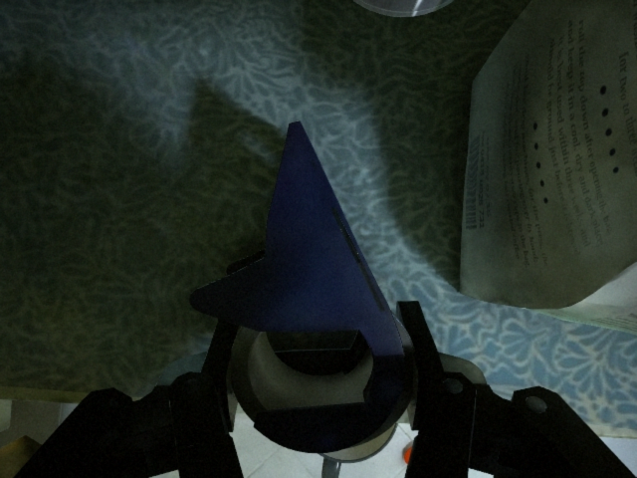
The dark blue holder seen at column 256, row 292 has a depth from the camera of 13.4 centimeters.
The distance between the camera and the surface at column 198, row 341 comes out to 19.7 centimeters.
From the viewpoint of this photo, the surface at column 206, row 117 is 20.2 centimeters away.
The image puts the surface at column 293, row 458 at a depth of 54.8 centimeters.
